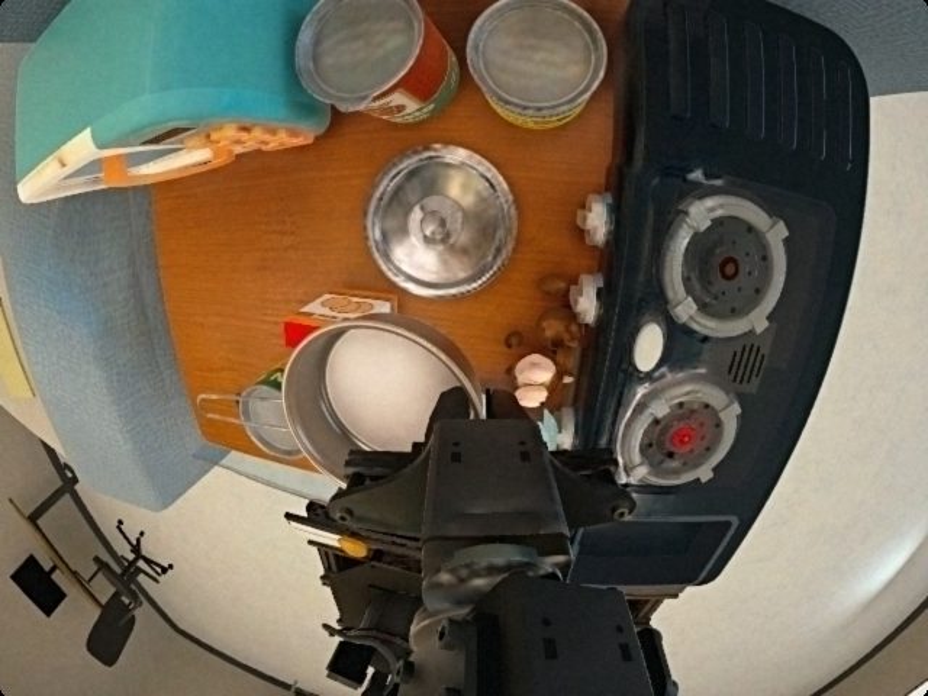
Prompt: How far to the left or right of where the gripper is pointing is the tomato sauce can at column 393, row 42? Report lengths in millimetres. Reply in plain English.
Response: Something like 37 millimeters to the left.

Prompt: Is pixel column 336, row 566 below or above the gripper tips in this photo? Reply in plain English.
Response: Pixel column 336, row 566 appears below the gripper tips in the photo.

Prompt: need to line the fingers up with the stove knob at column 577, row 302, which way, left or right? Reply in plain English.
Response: Right, no doubt.

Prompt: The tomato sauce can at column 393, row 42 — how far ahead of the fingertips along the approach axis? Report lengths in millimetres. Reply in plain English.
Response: 30 millimeters along the approach axis.

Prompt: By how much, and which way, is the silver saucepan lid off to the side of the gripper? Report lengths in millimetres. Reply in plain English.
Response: Estimate: 32 millimeters to the left.

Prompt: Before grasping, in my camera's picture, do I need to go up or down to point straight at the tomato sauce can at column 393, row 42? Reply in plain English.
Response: Up.

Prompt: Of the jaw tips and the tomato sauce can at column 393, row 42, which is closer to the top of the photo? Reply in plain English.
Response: The tomato sauce can at column 393, row 42 is closer to the top edge than the jaw tips.

